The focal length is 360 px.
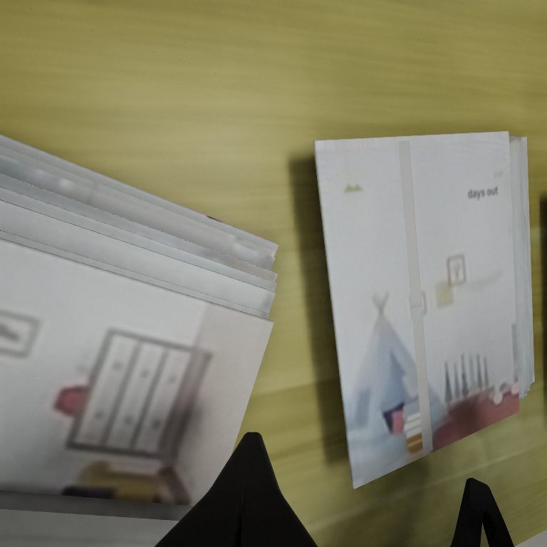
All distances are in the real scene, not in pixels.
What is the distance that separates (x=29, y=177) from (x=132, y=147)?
0.043 metres

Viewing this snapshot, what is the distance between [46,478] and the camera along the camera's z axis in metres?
0.132

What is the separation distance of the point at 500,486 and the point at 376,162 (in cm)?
26.1

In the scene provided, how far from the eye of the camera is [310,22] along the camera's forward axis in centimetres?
18.7

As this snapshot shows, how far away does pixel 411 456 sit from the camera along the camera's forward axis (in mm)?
203

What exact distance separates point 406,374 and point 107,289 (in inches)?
6.12

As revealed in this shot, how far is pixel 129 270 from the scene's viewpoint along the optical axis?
0.471 ft

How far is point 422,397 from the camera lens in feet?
0.664

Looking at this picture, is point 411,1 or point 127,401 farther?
point 411,1

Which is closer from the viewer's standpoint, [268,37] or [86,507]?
[86,507]

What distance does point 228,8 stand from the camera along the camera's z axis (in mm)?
172

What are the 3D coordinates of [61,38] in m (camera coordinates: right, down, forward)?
(-0.087, -0.097, 0.149)

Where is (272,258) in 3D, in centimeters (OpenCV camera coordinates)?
(-0.1, -0.8, 18.2)

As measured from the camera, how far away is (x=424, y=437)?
0.675 ft

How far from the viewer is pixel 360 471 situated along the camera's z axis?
0.190 metres

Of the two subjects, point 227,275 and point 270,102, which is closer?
point 227,275

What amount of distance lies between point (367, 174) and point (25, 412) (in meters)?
0.173
